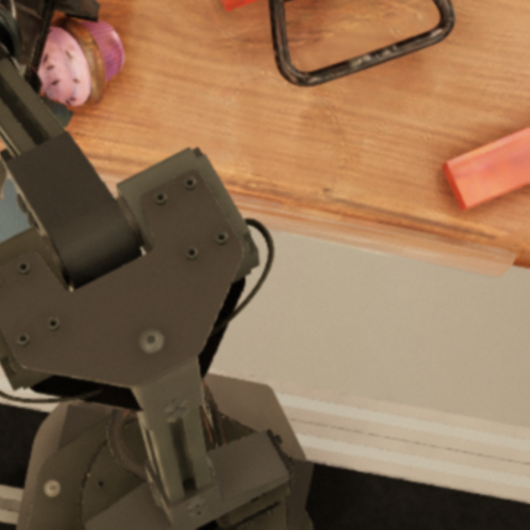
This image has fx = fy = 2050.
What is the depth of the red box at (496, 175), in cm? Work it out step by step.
True span ≈ 2.8 cm
Opposite edges: (484, 145), (504, 193)
Apparent span = √((504 − 484)² + (193 − 145)²) = 52 px
Distance = focal length × true span / apparent span = 2050 × 2.8 / 52 = 110.4 cm
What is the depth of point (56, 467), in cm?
107.3
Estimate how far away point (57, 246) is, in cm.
73.9
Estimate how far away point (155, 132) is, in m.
1.137
